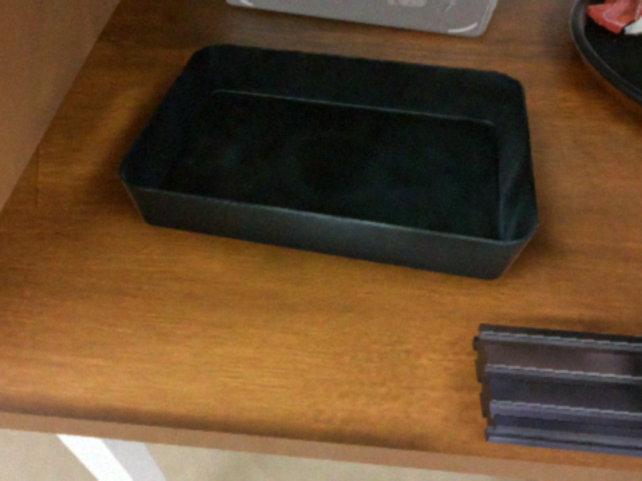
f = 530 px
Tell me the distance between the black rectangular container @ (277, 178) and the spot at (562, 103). Around 266 mm.
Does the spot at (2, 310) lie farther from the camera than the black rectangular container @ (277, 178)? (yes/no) No.
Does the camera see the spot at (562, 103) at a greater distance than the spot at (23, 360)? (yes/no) Yes.
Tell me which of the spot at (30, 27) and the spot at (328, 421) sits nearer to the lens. The spot at (328, 421).
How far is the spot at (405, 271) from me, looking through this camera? Around 348 mm.
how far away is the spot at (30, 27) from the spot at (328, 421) Around 383 mm.
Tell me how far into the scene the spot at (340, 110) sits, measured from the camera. Around 459 mm.
